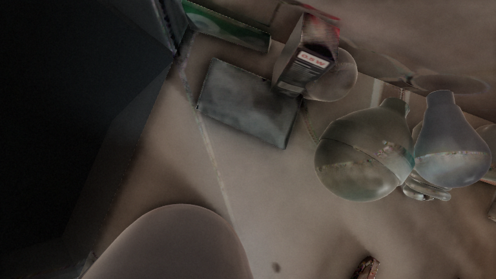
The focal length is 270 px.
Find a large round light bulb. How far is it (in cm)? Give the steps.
Position in the image: (348, 166)
Edge pixels: (317, 175), (411, 136)
Apparent size = sqrt((411 - 317)**2 + (175 - 136)**2) = 102 px
Real size ~ 9.1 cm
Depth = focal length * real size / apparent size = 270 * 9.1 / 102 = 24.1 cm
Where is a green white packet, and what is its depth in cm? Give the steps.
Position in the image: (194, 15)
Edge pixels: (184, 12), (269, 47)
Apparent size = sqrt((269 - 184)**2 + (47 - 12)**2) = 92 px
Real size ~ 8.8 cm
Depth = focal length * real size / apparent size = 270 * 8.8 / 92 = 25.8 cm
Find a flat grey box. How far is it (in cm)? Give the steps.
Position in the image: (246, 101)
Edge pixels: (203, 83), (294, 123)
Apparent size = sqrt((294 - 203)**2 + (123 - 83)**2) = 99 px
Real size ~ 10.4 cm
Depth = focal length * real size / apparent size = 270 * 10.4 / 99 = 28.4 cm
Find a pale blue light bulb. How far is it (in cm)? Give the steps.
Position in the image: (440, 135)
Edge pixels: (423, 115), (469, 185)
Apparent size = sqrt((469 - 423)**2 + (185 - 115)**2) = 84 px
Real size ~ 7.3 cm
Depth = focal length * real size / apparent size = 270 * 7.3 / 84 = 23.5 cm
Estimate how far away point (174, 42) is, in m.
0.276
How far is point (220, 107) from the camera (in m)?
0.280
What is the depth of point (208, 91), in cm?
27.8
